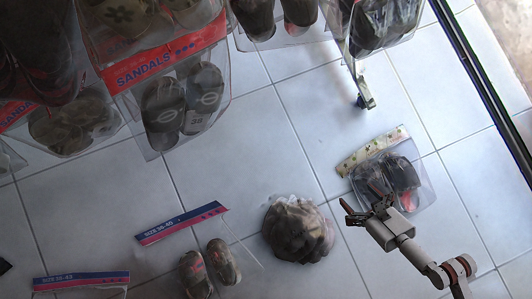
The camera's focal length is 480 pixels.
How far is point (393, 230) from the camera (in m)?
1.094
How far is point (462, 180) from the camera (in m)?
1.526
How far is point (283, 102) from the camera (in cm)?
150.1
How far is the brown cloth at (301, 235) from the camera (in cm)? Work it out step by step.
True span: about 20.9 cm
Opposite edges: (272, 203), (321, 258)
Span in the image = sqrt((321 - 272)^2 + (258 - 203)^2) = 74 px
Distance = focal length * true span / span in the image = 480 * 20.9 / 74 = 135.6 cm
